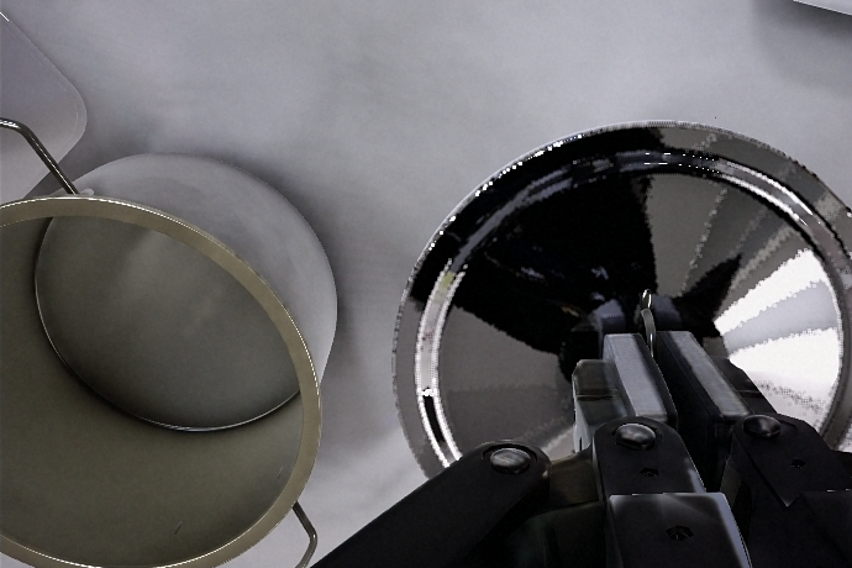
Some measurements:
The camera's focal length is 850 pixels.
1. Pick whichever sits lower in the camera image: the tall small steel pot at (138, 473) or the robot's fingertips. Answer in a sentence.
In the camera image, the tall small steel pot at (138, 473) appears lower than the robot's fingertips.
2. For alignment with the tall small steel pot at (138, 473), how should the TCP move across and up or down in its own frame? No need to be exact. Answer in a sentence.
Shift 5 inches left and 2 inches down.
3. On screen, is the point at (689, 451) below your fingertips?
Yes.
